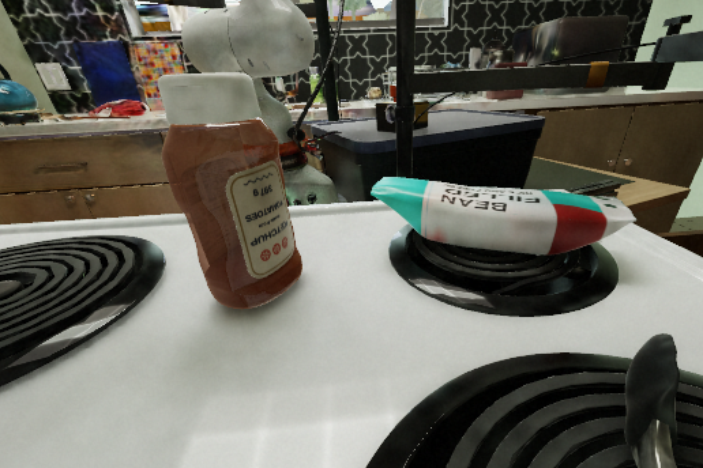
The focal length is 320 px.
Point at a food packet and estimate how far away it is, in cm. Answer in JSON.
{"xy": [477, 210], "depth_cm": 25.0}
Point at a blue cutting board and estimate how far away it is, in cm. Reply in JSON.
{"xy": [115, 79], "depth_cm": 167.4}
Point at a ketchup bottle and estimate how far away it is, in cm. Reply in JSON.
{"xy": [235, 180], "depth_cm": 19.7}
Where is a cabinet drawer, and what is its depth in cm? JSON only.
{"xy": [38, 166], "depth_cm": 126.4}
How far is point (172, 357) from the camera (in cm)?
19.8
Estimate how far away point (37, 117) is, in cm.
127.2
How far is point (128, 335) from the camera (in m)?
0.217
